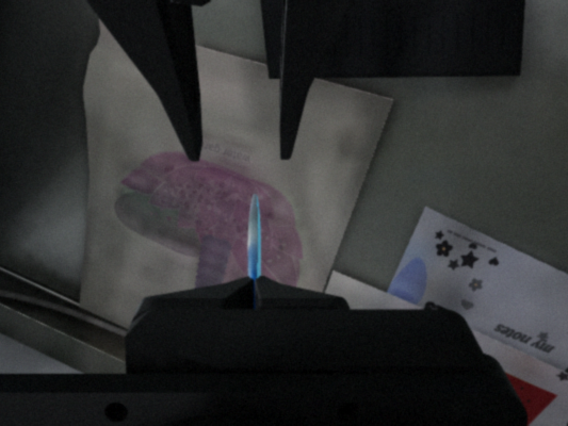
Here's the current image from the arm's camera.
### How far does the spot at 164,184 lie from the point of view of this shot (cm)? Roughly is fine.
53 centimeters or so.

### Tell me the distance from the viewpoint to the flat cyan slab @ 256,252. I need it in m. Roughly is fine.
Depth: 0.22 meters.

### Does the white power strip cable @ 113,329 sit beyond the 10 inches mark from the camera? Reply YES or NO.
YES

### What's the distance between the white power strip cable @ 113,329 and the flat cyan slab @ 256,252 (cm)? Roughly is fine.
Approximately 43 centimeters.

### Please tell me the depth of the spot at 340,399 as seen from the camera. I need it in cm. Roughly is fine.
The spot at 340,399 sits about 11 centimeters away.

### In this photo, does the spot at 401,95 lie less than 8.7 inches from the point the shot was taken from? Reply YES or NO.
NO

